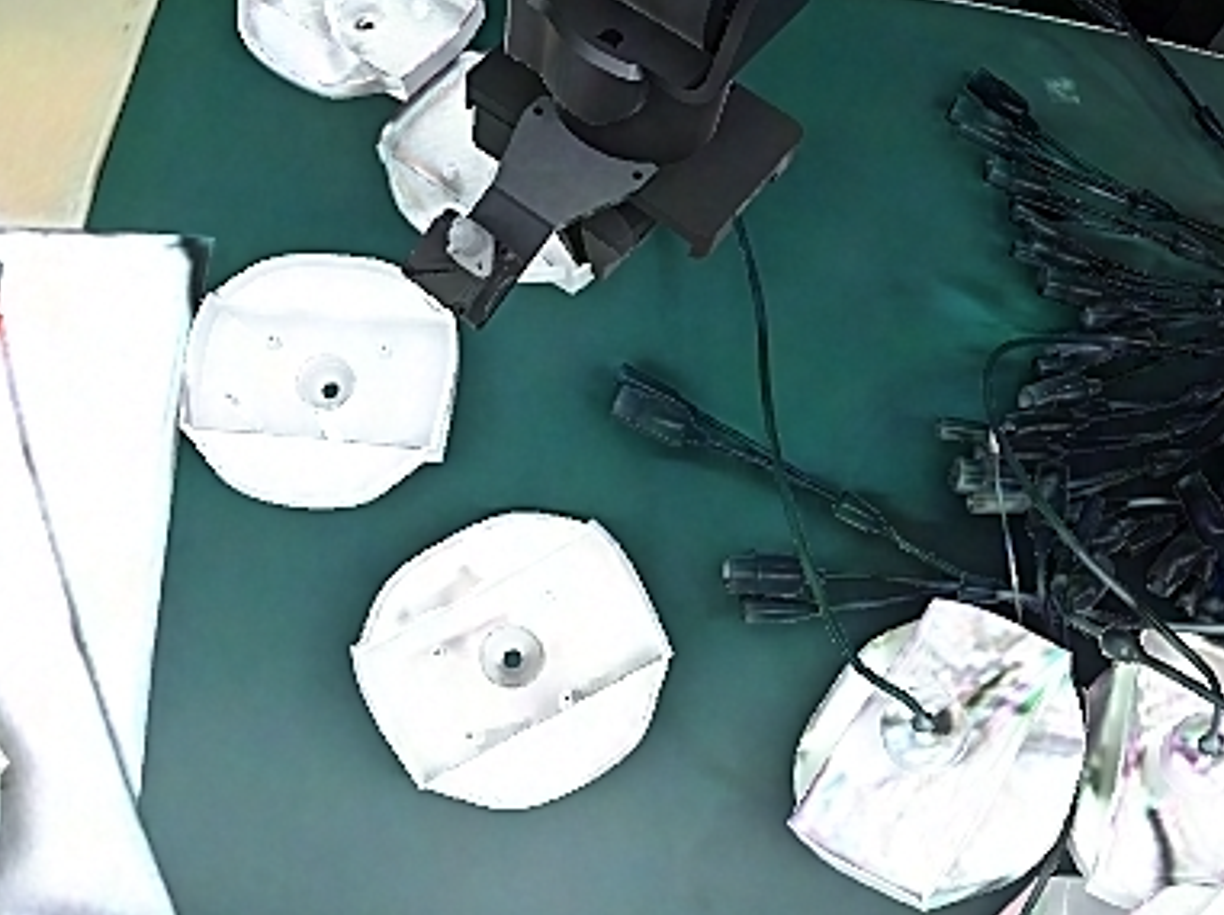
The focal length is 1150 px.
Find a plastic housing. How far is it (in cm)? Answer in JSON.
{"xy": [595, 598], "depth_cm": 43.9}
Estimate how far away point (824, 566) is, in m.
0.45
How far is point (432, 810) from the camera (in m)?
0.43
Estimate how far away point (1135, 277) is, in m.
0.47
